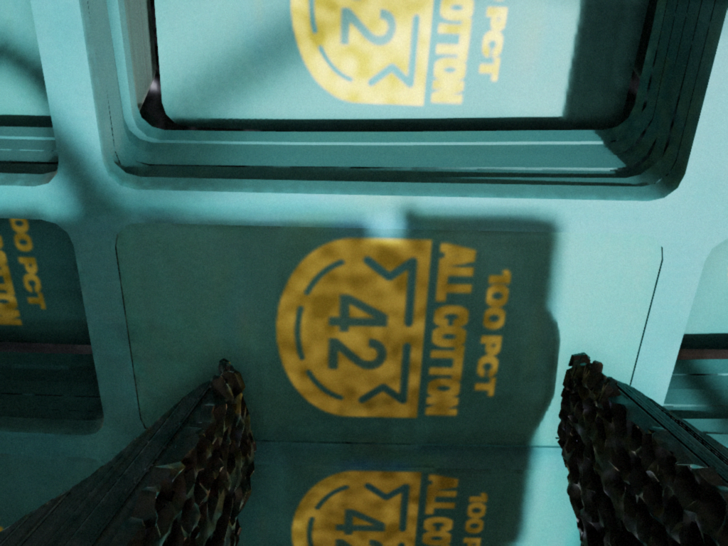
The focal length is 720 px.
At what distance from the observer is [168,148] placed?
11.3cm

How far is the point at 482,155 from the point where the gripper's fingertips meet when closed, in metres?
0.04

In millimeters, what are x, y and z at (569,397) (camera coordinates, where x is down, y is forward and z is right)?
(18, 103, 29)

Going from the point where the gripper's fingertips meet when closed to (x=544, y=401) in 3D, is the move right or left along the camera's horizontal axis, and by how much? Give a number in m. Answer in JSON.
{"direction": "right", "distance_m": 0.023}

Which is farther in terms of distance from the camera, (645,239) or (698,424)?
(698,424)

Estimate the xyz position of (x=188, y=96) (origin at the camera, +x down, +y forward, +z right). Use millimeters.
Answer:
(-30, 123, -30)

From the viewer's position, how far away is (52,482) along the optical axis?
12.8cm

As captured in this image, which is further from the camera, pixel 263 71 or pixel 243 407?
pixel 263 71

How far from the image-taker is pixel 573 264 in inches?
4.13

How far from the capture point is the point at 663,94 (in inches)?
4.13

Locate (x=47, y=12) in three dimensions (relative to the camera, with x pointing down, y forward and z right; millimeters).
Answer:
(-32, 90, -39)

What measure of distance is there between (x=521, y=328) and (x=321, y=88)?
5.2cm

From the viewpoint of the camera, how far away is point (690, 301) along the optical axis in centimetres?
10.7

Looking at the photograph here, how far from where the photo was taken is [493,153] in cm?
11.2

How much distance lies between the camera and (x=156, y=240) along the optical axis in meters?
0.10

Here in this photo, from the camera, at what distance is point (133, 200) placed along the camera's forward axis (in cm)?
10.1

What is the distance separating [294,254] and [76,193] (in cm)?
3.2

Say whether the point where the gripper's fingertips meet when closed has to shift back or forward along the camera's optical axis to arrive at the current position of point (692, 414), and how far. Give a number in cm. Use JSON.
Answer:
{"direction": "forward", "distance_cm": 2.4}

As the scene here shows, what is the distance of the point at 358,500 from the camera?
128 millimetres

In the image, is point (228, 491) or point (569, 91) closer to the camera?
point (228, 491)

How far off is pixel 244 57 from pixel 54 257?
5.4 centimetres

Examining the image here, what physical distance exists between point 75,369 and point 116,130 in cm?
5.3

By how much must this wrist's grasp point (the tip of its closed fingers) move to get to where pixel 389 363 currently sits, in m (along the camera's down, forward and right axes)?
(-0.005, 0.009, -0.002)

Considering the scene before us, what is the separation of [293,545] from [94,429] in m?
0.04
